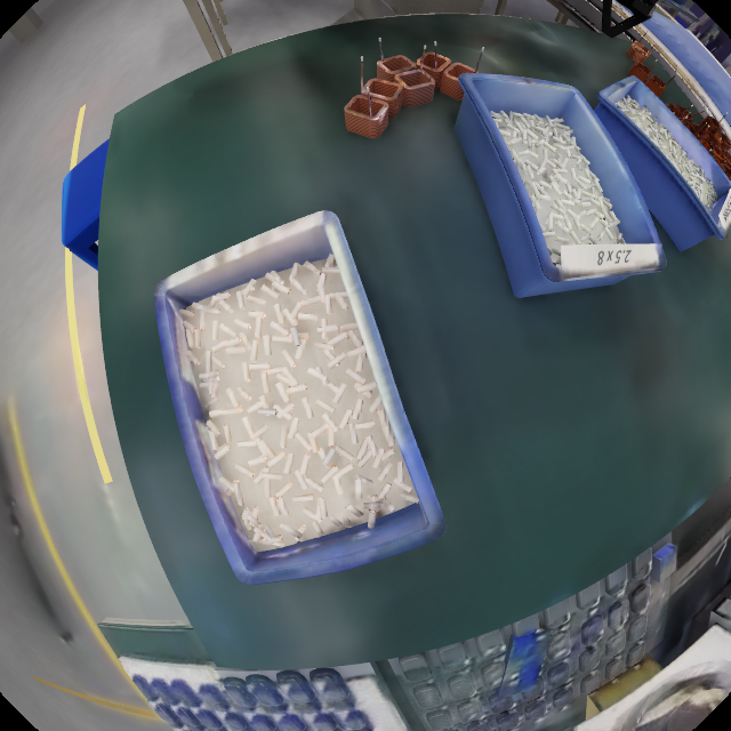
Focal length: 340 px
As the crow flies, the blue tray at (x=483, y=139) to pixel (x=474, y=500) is 240 millimetres.
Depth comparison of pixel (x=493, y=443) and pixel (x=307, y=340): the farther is pixel (x=493, y=443).
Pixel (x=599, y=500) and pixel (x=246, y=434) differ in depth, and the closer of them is pixel (x=246, y=434).
